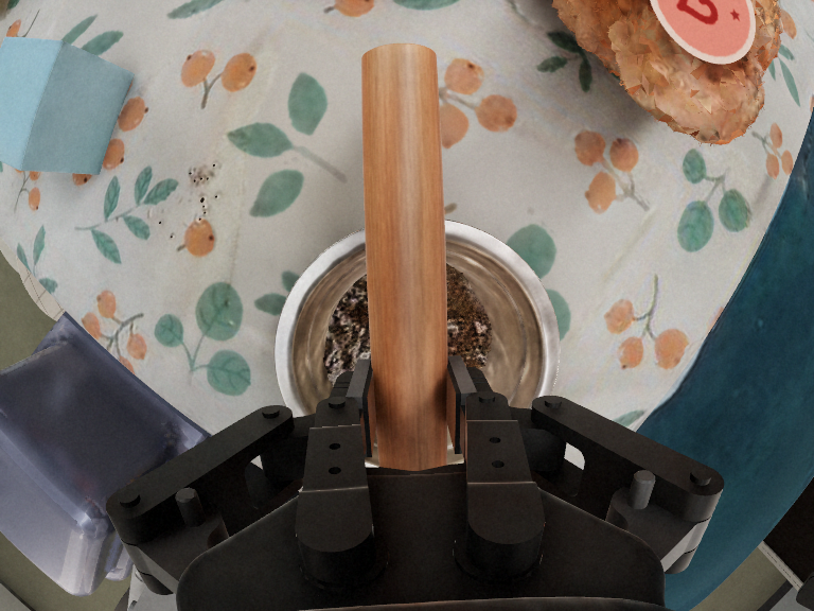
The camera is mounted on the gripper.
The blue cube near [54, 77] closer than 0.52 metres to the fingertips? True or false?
True
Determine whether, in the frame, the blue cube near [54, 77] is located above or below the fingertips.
Above
